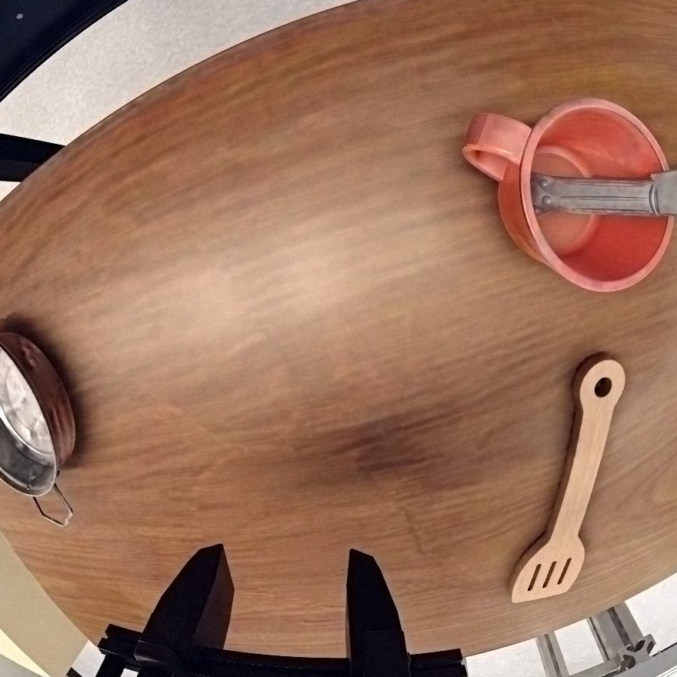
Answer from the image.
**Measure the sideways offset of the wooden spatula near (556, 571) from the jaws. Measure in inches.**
right: 5.5

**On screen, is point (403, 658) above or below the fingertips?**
below

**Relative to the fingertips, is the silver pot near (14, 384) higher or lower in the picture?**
higher

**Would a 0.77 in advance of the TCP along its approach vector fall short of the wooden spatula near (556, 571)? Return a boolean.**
true

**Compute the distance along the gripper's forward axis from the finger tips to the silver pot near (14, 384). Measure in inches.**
2.9

